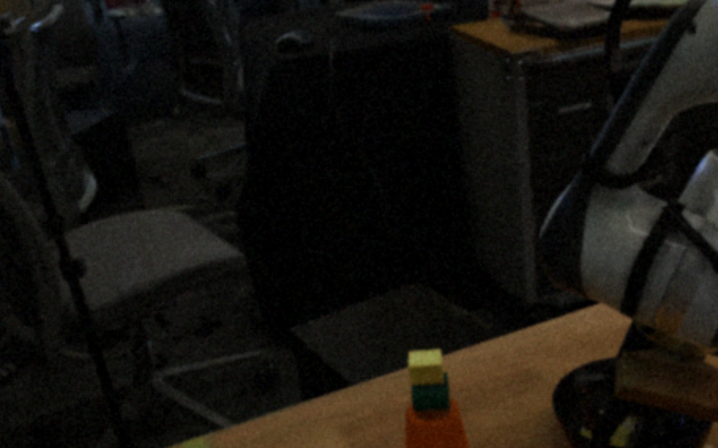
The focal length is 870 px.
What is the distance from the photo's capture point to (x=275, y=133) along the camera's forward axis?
250.3cm

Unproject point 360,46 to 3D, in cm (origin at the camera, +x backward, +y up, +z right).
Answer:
(-253.5, 50.7, 0.7)

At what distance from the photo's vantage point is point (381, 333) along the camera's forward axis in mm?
1741

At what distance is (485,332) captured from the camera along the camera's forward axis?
1.687 meters

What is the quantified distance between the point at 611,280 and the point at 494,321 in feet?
6.870

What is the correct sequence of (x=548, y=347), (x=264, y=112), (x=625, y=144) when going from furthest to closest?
1. (x=264, y=112)
2. (x=548, y=347)
3. (x=625, y=144)

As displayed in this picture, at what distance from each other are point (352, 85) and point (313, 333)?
0.959 meters

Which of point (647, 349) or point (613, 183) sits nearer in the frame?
point (613, 183)

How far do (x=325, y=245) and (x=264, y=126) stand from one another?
38.2 cm

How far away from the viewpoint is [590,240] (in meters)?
0.665

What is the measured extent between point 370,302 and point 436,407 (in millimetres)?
989

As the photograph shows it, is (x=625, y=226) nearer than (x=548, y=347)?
Yes

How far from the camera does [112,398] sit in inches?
54.81

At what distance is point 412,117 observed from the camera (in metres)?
2.580

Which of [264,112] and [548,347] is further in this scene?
[264,112]

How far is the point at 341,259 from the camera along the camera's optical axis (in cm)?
259.2

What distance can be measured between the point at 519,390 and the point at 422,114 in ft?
5.300

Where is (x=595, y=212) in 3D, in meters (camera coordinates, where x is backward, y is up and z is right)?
(-0.660, 0.009, 0.182)

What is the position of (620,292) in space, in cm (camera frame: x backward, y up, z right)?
(-66.5, -5.3, 20.4)

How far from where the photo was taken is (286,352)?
8.951 feet

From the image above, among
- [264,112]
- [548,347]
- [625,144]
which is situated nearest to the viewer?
[625,144]

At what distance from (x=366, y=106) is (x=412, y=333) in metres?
0.989

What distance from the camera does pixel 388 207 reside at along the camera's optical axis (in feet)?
8.552
